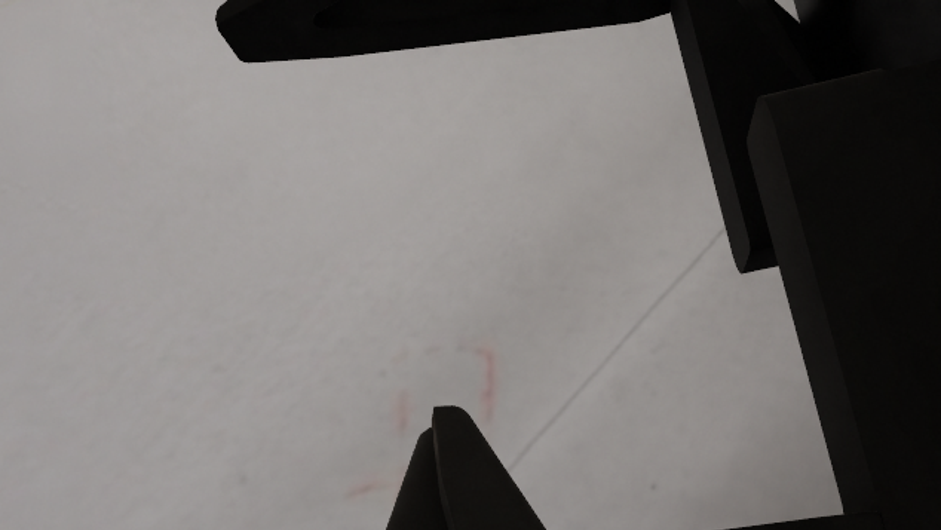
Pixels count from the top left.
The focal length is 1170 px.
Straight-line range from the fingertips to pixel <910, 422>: 5.4 centimetres.
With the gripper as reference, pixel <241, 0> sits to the left.
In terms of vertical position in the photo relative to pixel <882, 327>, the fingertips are further down.
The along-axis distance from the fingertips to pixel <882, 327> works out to 1.8 centimetres.
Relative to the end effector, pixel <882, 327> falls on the right.
